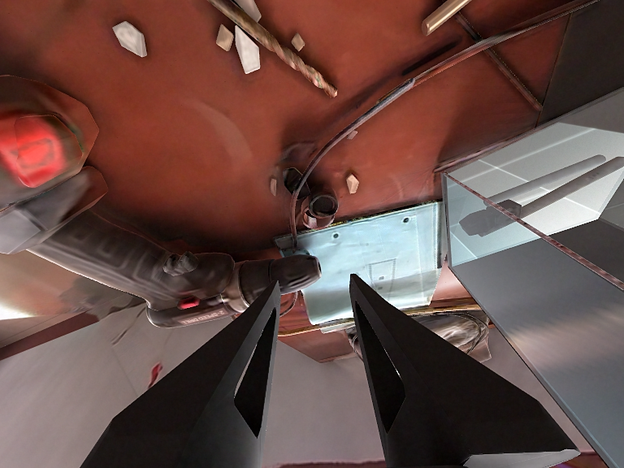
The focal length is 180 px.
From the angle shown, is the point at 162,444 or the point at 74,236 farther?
the point at 74,236

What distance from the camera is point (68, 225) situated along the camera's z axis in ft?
0.41

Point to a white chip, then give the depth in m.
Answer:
(249, 58), 0.100 m

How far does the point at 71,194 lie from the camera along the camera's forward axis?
0.12 m

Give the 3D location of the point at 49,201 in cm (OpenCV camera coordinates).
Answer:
(-15.1, -1.9, 10.5)

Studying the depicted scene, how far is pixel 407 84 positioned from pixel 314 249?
0.491 feet

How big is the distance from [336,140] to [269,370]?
13.8 cm

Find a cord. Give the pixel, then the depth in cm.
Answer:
(457,58), 10.4 cm

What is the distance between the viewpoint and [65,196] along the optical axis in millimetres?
112

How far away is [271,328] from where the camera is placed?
0.310 ft

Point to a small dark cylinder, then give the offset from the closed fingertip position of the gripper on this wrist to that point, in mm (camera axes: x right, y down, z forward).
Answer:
(318, 205), offset (4, -54, 41)

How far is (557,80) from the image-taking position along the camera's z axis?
0.12 metres

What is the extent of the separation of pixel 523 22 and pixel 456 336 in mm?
408

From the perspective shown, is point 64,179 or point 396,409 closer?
point 396,409

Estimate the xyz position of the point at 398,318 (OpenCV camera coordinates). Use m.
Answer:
(0.029, 0.029, 0.062)

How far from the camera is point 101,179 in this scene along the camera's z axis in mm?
136

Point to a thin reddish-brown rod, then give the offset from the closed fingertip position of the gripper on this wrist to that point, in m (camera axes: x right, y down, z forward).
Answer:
[487, 51], offset (0.100, -0.136, -0.005)

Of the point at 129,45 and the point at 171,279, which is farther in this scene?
the point at 171,279

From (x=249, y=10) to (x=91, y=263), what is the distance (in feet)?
0.64

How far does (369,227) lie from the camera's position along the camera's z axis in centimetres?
18.5

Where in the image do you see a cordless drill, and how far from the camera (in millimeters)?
(113, 254), 139 millimeters

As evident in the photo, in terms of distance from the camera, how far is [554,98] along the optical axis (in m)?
0.12
